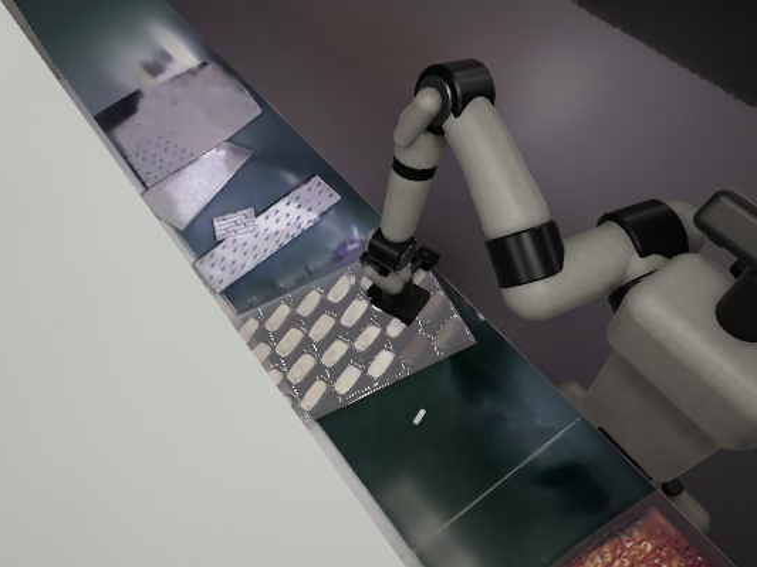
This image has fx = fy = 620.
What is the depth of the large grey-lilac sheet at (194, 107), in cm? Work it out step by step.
True size ≈ 22.2 cm
Edge pixels: (171, 126), (234, 78)
Apparent size = √((234 − 171)² + (126 − 78)²) = 79 px
Depth = focal length × true size / apparent size = 620 × 22.2 / 79 = 174.2 cm
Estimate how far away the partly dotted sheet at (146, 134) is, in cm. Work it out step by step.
True size ≈ 15.3 cm
Edge pixels: (120, 154), (166, 120)
Apparent size = √((166 − 120)² + (154 − 120)²) = 57 px
Depth = focal length × true size / apparent size = 620 × 15.3 / 57 = 166.4 cm
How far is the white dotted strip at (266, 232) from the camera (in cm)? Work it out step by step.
True size ≈ 36.5 cm
Edge pixels: (203, 278), (329, 187)
Apparent size = √((329 − 203)² + (278 − 187)²) = 155 px
Depth = focal length × true size / apparent size = 620 × 36.5 / 155 = 146.0 cm
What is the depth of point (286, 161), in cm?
154.0
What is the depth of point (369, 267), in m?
1.055
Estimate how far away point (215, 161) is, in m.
1.576
